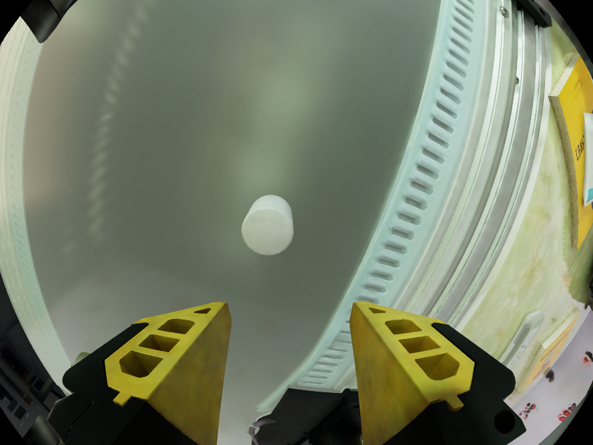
Please report the distance between the lens and the long translucent case located at (x=531, y=319).
a) 11.1 inches b) 6.9 inches
Answer: b) 6.9 inches
Which is nearer to the camera, would you say: the small white cylinder located at (x=275, y=235) or the surface at (x=471, y=308)?
a) the small white cylinder located at (x=275, y=235) b) the surface at (x=471, y=308)
Answer: a) the small white cylinder located at (x=275, y=235)
Which would the camera see as farther away: the surface at (x=487, y=213) or the surface at (x=261, y=217)?
a) the surface at (x=261, y=217) b) the surface at (x=487, y=213)
Answer: b) the surface at (x=487, y=213)
Of the two, the surface at (x=269, y=227) and the surface at (x=458, y=276), which one is farther back?
a) the surface at (x=458, y=276) b) the surface at (x=269, y=227)
Answer: a) the surface at (x=458, y=276)
Say how far the surface at (x=269, y=227) is from the small white cylinder located at (x=275, y=235).
Answer: 0.2 inches
